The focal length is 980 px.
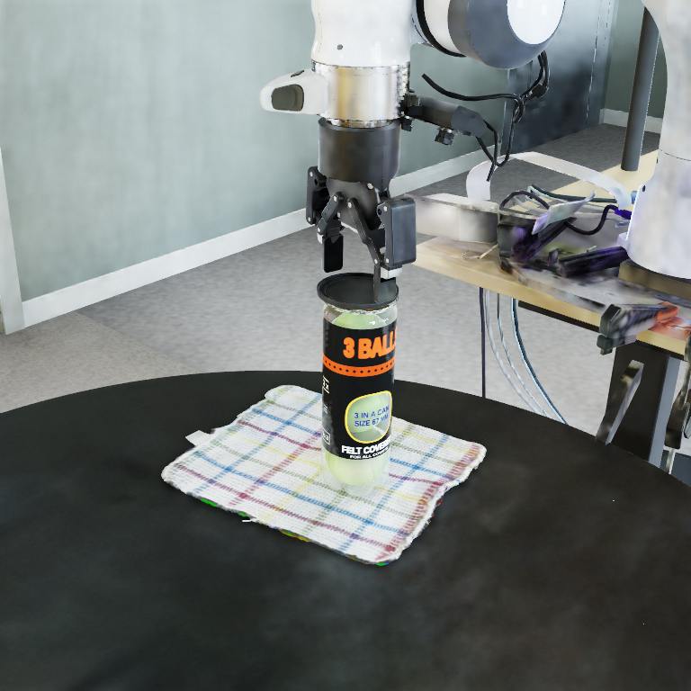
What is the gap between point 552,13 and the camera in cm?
80.0

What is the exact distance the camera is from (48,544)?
0.962 meters

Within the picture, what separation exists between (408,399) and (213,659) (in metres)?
0.488

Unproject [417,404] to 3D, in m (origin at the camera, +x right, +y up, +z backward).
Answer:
(0.089, -0.074, -1.225)

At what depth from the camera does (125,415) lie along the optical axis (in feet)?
3.894

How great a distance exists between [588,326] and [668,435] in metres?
0.225

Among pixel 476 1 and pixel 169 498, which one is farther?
pixel 169 498

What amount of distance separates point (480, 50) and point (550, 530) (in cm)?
48.1

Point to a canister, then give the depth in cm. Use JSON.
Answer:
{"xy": [356, 444], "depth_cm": 99.7}

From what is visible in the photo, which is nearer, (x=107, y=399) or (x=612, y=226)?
(x=107, y=399)

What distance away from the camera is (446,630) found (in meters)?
0.867

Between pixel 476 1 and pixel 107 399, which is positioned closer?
pixel 476 1

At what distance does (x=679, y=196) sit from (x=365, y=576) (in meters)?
0.599

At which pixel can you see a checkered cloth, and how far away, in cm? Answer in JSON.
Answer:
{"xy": [276, 444], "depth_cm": 112.6}

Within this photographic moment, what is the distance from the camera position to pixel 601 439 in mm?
1148

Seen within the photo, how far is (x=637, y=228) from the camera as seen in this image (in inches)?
48.90

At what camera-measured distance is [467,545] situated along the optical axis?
0.974m

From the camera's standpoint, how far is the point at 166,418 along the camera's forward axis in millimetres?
1181

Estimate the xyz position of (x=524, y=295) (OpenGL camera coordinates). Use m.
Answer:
(0.231, 0.065, -1.272)
